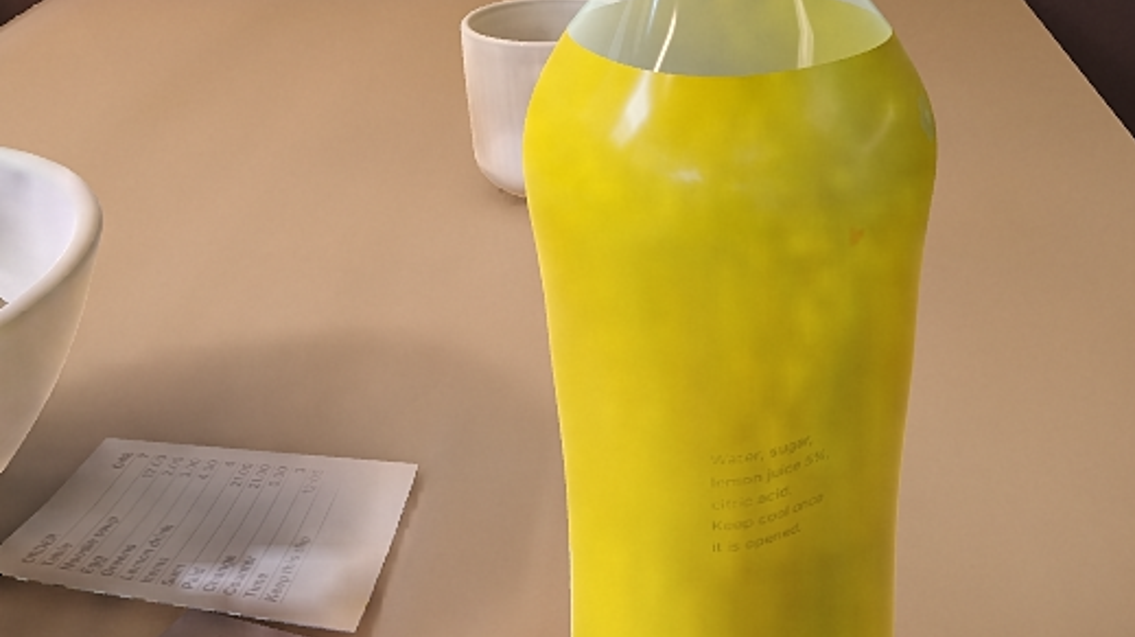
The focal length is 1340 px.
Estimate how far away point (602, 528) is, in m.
0.246
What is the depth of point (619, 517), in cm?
23.8
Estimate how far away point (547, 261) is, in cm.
21.9
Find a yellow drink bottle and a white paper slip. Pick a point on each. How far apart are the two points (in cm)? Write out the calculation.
Yellow drink bottle: pixel (724, 1), depth ~ 19.2 cm
White paper slip: pixel (138, 535), depth ~ 41.1 cm
Gap in the image plane ~ 20.1 cm
Depth gap = 41.1 - 19.2 = 21.9 cm
Total distance = sqrt(gap in the image plane**2 + depth gap**2) = sqrt(20.1**2 + 21.9**2) = 29.7 cm
